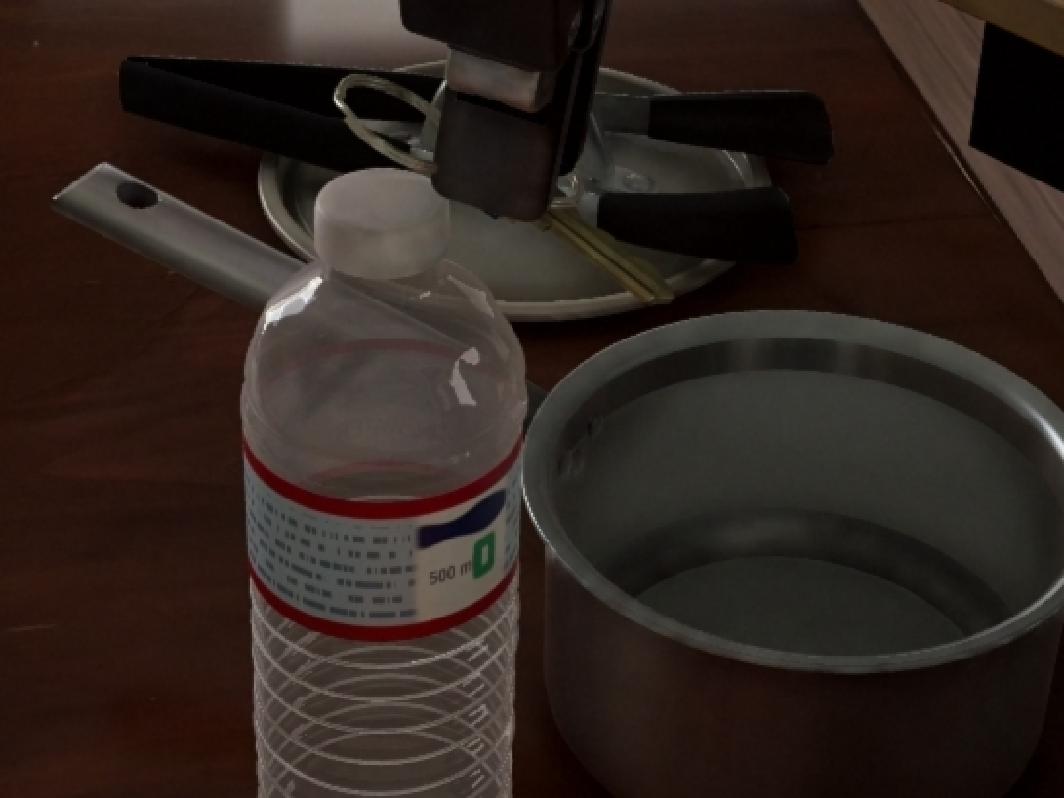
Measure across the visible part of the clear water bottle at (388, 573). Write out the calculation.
Real size ≈ 6.1 cm
Opposite edges: (249, 573), (518, 573)
Size in the image = 518 − 249 = 269 px
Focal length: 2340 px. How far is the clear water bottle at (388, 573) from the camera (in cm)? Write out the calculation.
Distance = focal length × real size ÷ size in the image = 2340 × 6.1 ÷ 269 = 53.1 cm
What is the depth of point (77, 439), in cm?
74.2
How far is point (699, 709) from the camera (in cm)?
57.6
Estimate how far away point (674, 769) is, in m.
0.590
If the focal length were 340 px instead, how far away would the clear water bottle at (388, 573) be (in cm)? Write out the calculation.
Distance = focal length × real size ÷ size in the image = 340 × 6.1 ÷ 269 = 7.7 cm
